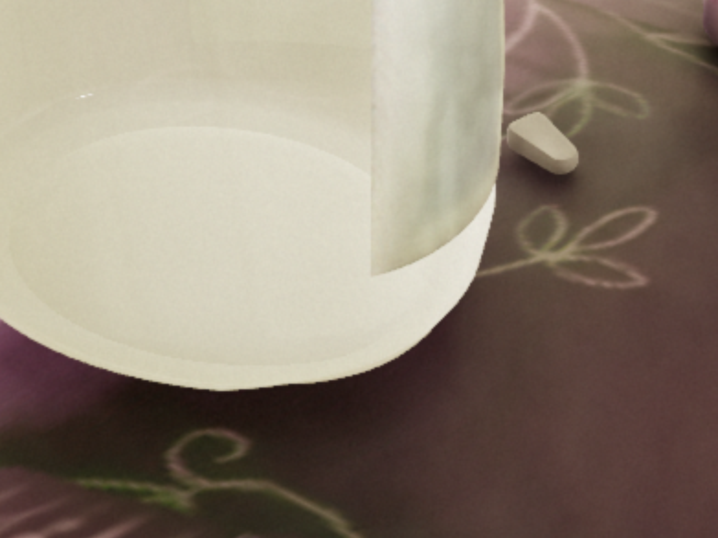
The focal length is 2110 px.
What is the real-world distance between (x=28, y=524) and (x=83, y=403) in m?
0.03

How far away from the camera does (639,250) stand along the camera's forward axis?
11.64 inches

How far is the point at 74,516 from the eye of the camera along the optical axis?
25.0 cm

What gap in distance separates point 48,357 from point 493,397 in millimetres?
59

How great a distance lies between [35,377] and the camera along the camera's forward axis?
10.86 inches

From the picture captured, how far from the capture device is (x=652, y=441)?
26.0cm

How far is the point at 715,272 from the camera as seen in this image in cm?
29.0

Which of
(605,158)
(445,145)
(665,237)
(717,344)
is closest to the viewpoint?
(445,145)

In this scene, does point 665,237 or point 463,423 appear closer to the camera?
point 463,423

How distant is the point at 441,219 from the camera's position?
25.5 centimetres

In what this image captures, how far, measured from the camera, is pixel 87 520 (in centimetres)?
24.9

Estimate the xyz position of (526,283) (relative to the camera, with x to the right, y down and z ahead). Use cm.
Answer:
(2.3, 0.2, 29.0)

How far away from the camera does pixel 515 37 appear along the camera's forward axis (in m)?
0.35

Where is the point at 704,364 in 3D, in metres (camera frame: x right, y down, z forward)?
(0.045, 0.012, 0.273)

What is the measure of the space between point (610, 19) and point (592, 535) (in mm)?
138

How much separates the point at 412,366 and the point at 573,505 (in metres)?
0.04

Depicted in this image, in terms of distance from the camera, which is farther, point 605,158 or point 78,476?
point 605,158
